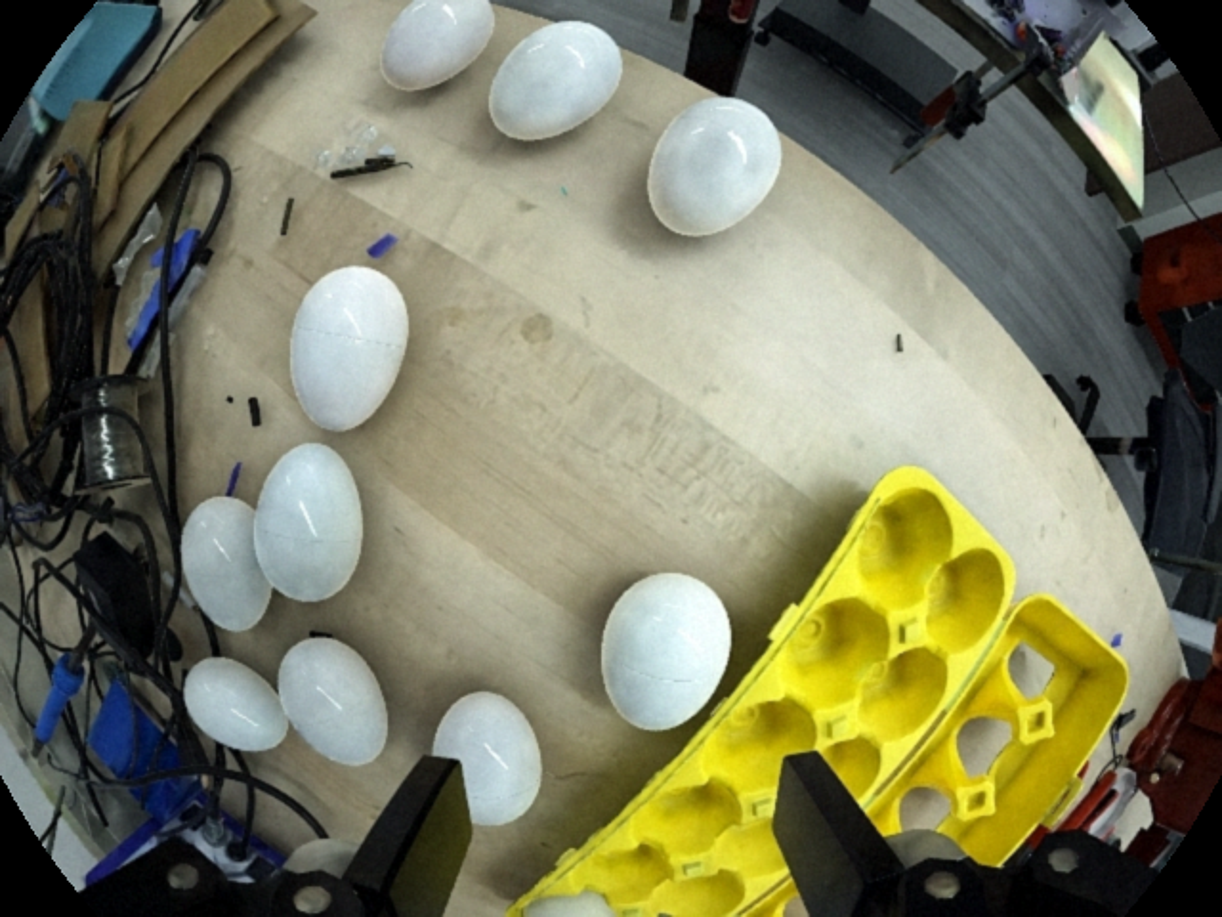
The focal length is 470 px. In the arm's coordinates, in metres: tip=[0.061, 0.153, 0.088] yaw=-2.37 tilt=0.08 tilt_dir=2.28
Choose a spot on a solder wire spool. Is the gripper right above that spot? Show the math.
Solder wire spool: pixel (117, 455)
Going straight down, the gripper lands at: (619, 655)
Gap right in the picture ≈ -0.254 m
Gap up in the picture ≈ 0.066 m
Picture right, in the arm's axes = (cos(yaw), sin(yaw)) = (cos(-2.37), sin(-2.37)) = (-0.717, -0.697)
Picture up, in the arm's axes = (-sin(yaw), cos(yaw)) = (0.697, -0.717)
Move = gap right × picture right + gap up × picture up = -0.254 × (-0.717, -0.697) + 0.066 × (0.697, -0.717) = (0.228, 0.130) m
Target = tip + move = (0.061, 0.153) + (0.228, 0.130) = (0.289, 0.283) m
Length of the move = √(0.228² + 0.130²) = 0.262 m
Lined up (within 0.02 m)? 0.262 ≥ 0.02, so no
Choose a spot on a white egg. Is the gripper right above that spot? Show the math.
White egg: pixel (327, 547)
Going straight down, the gripper lands at: (619, 655)
Gap right in the picture ≈ -0.104 m
Gap up in the picture ≈ 0.033 m
Picture right, in the arm's axes = (cos(yaw), sin(yaw)) = (cos(-2.37), sin(-2.37)) = (-0.717, -0.697)
Picture up, in the arm's axes = (-sin(yaw), cos(yaw)) = (0.697, -0.717)
Move = gap right × picture right + gap up × picture up = -0.104 × (-0.717, -0.697) + 0.033 × (0.697, -0.717) = (0.098, 0.049) m
Target = tip + move = (0.061, 0.153) + (0.098, 0.049) = (0.159, 0.202) m
Length of the move = √(0.098² + 0.049²) = 0.110 m
Lined up (within 0.02 m)? 0.110 ≥ 0.02, so no
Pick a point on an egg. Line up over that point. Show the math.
Egg: pixel (724, 170)
Going straight down, the gripper lands at: (619, 655)
Gap right in the picture ≈ 0.035 m
Gap up in the picture ≈ 0.160 m
Picture right, in the arm's axes = (cos(yaw), sin(yaw)) = (cos(-2.37), sin(-2.37)) = (-0.717, -0.697)
Picture up, in the arm's axes = (-sin(yaw), cos(yaw)) = (0.697, -0.717)
Move = gap right × picture right + gap up × picture up = 0.035 × (-0.717, -0.697) + 0.160 × (0.697, -0.717) = (0.086, -0.139) m
Target = tip + move = (0.061, 0.153) + (0.086, -0.139) = (0.147, 0.014) m
Length of the move = √(0.086² + (-0.139)²) = 0.163 m
Lined up before moving (within 0.02 m)? 0.163 ≥ 0.02, so no
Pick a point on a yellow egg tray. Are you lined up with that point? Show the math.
Yellow egg tray: pixel (892, 692)
Going straight down, the gripper lands at: (619, 655)
Gap right in the picture ≈ 0.129 m
Gap up in the picture ≈ -0.047 m
Picture right, in the arm's axes = (cos(yaw), sin(yaw)) = (cos(-2.37), sin(-2.37)) = (-0.717, -0.697)
Picture up, in the arm's axes = (-sin(yaw), cos(yaw)) = (0.697, -0.717)
Move = gap right × picture right + gap up × picture up = 0.129 × (-0.717, -0.697) + (-0.047) × (0.697, -0.717) = (-0.125, -0.056) m
Target = tip + move = (0.061, 0.153) + (-0.125, -0.056) = (-0.064, 0.097) m
Length of the move = √((-0.125)² + (-0.056)²) = 0.137 m
Lined up (within 0.02 m)? 0.137 ≥ 0.02, so no
